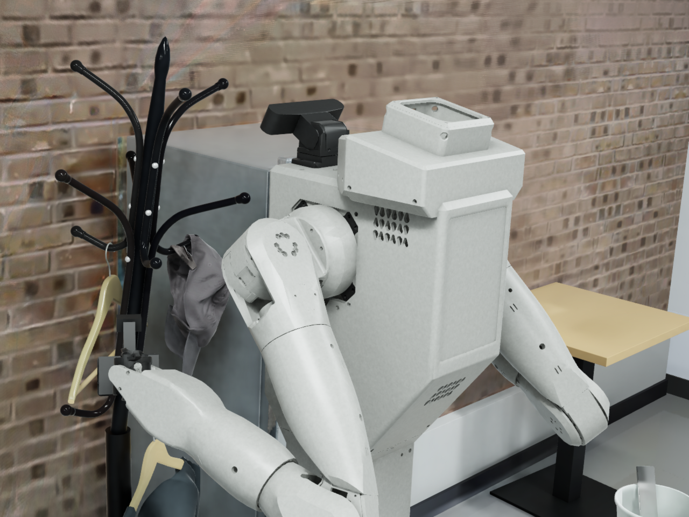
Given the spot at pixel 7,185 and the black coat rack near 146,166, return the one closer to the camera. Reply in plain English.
The black coat rack near 146,166 is the nearer one.

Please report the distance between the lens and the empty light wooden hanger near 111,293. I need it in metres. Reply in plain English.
Depth: 2.13 m.

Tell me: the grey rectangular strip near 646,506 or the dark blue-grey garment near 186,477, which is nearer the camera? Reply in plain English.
The dark blue-grey garment.

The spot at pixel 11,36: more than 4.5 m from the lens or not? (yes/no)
No.

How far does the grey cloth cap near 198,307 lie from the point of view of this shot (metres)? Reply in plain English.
Approximately 2.16 m.

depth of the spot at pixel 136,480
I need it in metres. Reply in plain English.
Roughly 2.79 m from the viewpoint.

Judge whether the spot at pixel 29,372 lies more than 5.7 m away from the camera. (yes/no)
No.

